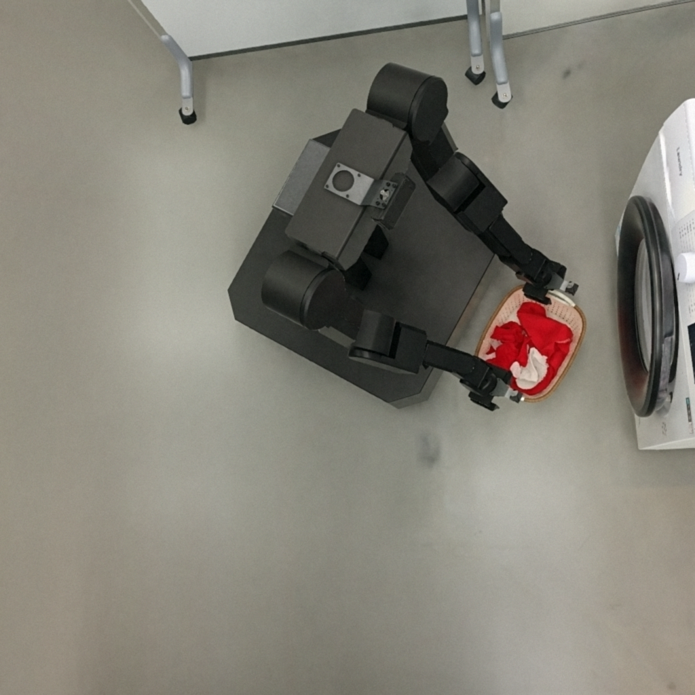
How far is the surface at x=572, y=509 from me, looking through this camera (feet)?
=> 7.1 ft.
Is the surface at x=436, y=465 less than 20 ft away from where the picture was taken? Yes or no?
=> Yes.
How far does the camera sit from the surface at x=150, y=346 (feet)?
=> 8.1 ft.
Can you tell how far the surface at x=180, y=55 is from the camera (feet)?
=> 8.1 ft.
At what distance from the camera does the surface at x=311, y=459 appear (feet)?
=> 7.6 ft.
